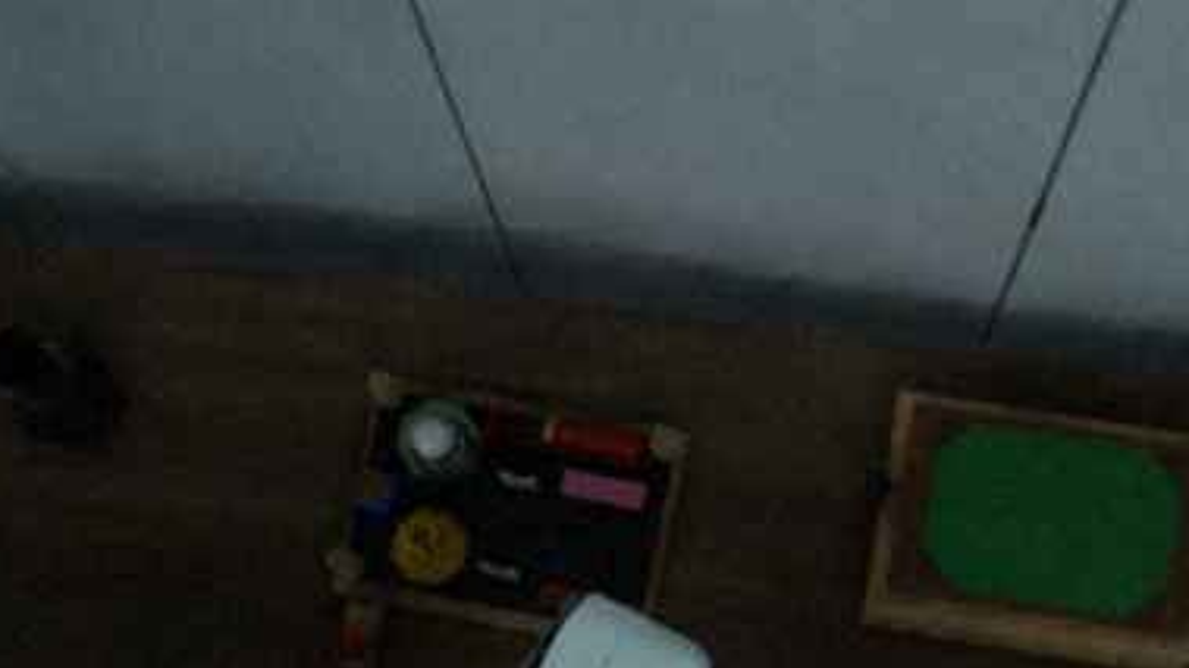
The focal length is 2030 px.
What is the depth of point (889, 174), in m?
1.328
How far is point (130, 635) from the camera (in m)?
1.514
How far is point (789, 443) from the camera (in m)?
1.501
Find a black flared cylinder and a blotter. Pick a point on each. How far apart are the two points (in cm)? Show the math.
Black flared cylinder: pixel (61, 381), depth ≈ 145.3 cm
Blotter: pixel (1018, 500), depth ≈ 140.6 cm
Offset in the image plane ≈ 68.2 cm
Depth offset = 145.3 − 140.6 = 4.7 cm
Straight-line distance = √(offset in the image plane² + depth offset²) = √(68.2² + 4.7²) = 68.4 cm
